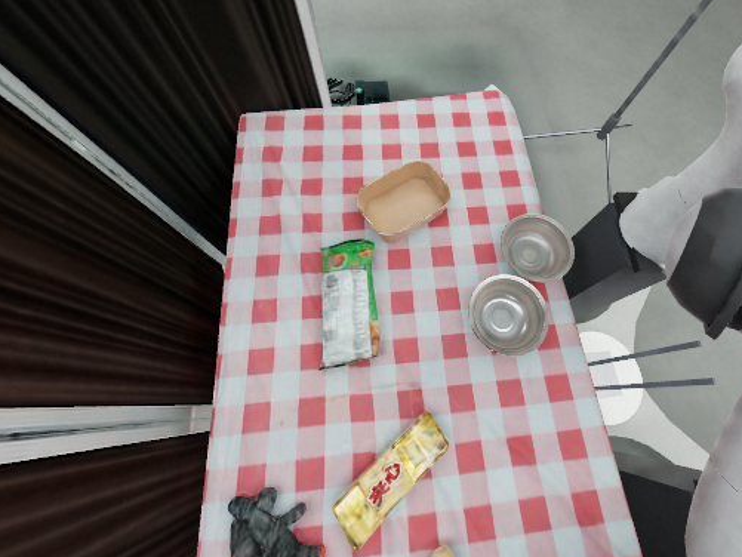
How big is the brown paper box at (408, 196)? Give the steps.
Real span ≈ 16.4 cm
Opposite edges: (367, 222), (441, 176)
Span in the image = √((441 − 367)² + (222 − 176)²) = 87 px
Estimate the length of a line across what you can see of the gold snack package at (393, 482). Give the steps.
Real span ≈ 5.9 cm
Opposite edges: (372, 463), (407, 494)
Span in the image = √((407 − 372)² + (494 − 463)²) = 47 px
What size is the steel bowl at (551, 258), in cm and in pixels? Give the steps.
Real span ≈ 13.3 cm
Opposite edges: (510, 220), (564, 275)
Span in the image = √((564 − 510)² + (275 − 220)²) = 77 px
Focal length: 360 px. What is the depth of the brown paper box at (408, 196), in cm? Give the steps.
Distance from the camera = focal length × real span ÷ span in the image = 360 × 16.4 ÷ 87 = 67.9 cm
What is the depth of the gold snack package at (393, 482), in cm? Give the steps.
Distance from the camera = focal length × real span ÷ span in the image = 360 × 5.9 ÷ 47 = 45.2 cm
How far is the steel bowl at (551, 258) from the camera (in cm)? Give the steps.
Distance from the camera = focal length × real span ÷ span in the image = 360 × 13.3 ÷ 77 = 62.2 cm
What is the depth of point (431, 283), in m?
0.643
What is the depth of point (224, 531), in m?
0.479
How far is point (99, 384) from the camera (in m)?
0.497
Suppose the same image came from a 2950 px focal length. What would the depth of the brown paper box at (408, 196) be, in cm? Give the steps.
Distance from the camera = focal length × real span ÷ span in the image = 2950 × 16.4 ÷ 87 = 556.1 cm
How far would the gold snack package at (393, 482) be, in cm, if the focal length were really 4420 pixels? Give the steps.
Distance from the camera = focal length × real span ÷ span in the image = 4420 × 5.9 ÷ 47 = 554.9 cm
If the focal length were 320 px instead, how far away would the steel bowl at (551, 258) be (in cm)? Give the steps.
Distance from the camera = focal length × real span ÷ span in the image = 320 × 13.3 ÷ 77 = 55.3 cm
